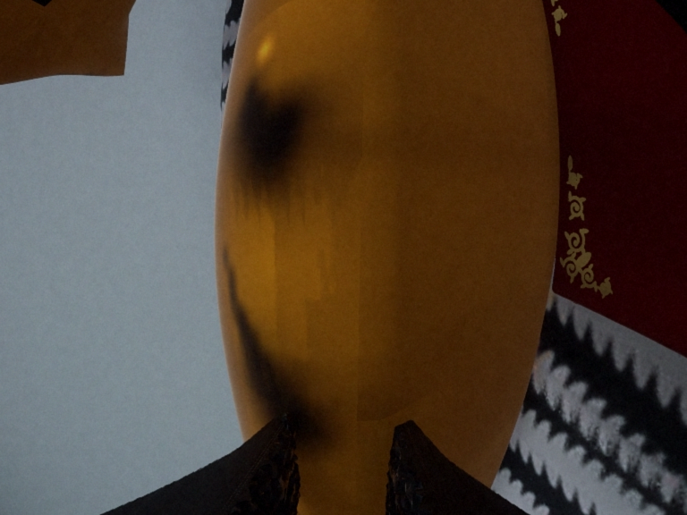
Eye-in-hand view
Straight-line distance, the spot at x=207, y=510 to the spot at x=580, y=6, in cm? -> 17.9 cm
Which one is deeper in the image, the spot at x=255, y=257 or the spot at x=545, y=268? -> the spot at x=545, y=268
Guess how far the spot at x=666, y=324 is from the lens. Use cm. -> 7.4 cm
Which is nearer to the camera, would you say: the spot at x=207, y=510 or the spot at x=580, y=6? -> the spot at x=207, y=510
